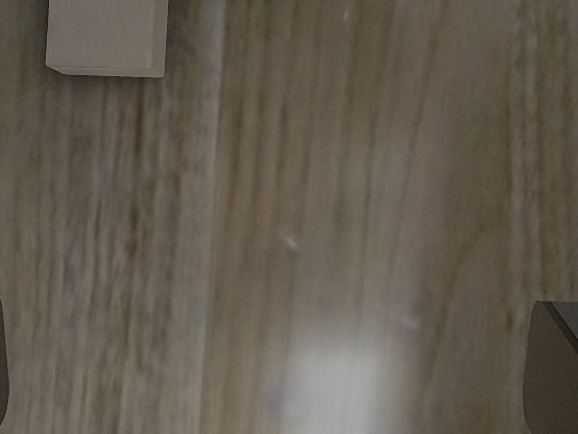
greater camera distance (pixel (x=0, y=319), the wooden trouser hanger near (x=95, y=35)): the wooden trouser hanger near (x=95, y=35)
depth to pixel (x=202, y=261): 23.9 cm
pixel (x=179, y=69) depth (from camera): 24.1 cm
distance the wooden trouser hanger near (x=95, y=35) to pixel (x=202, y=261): 6.3 cm
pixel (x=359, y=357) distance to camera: 23.9 cm
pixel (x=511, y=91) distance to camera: 24.1 cm
